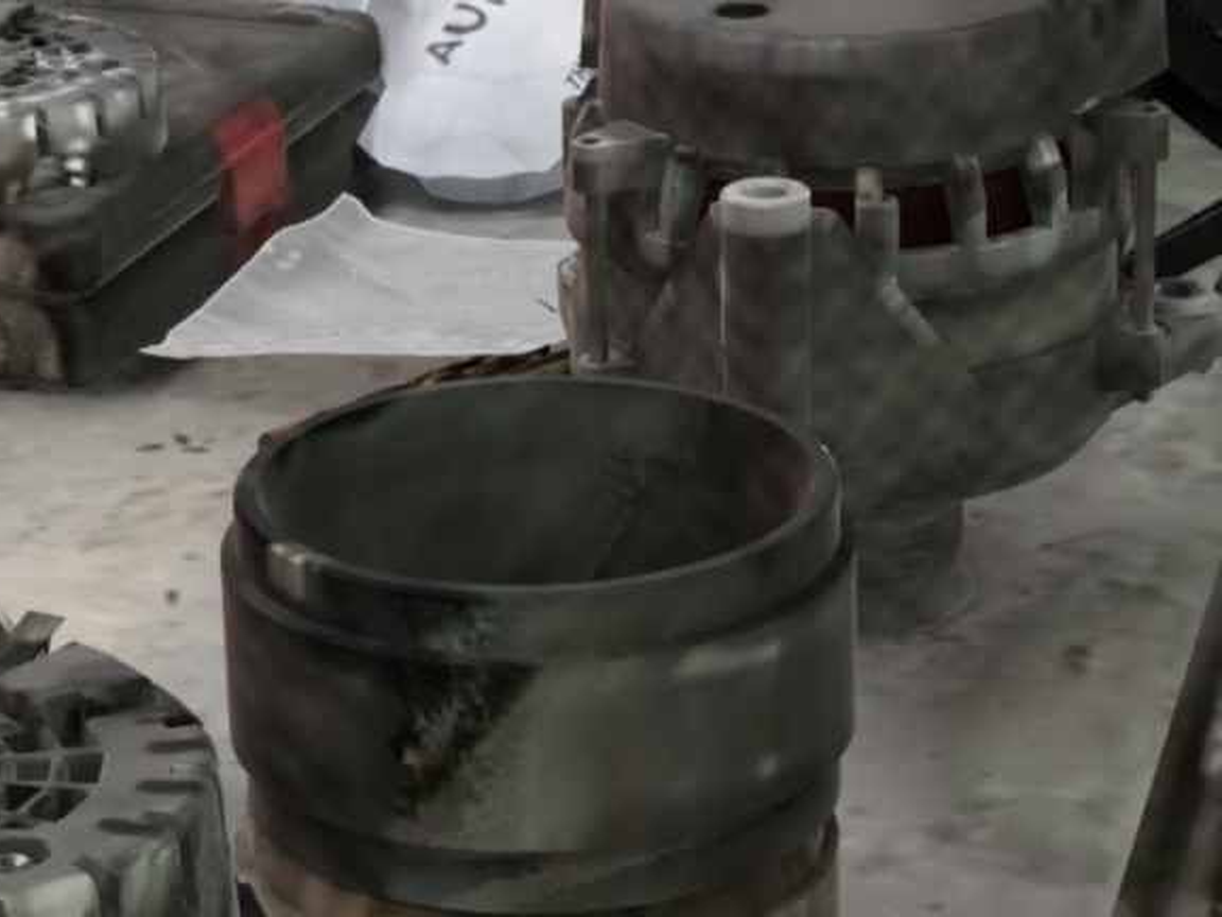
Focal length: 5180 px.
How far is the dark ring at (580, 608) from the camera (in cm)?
97.5
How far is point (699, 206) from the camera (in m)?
1.163
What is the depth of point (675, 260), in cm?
116.2
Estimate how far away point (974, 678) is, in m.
1.194
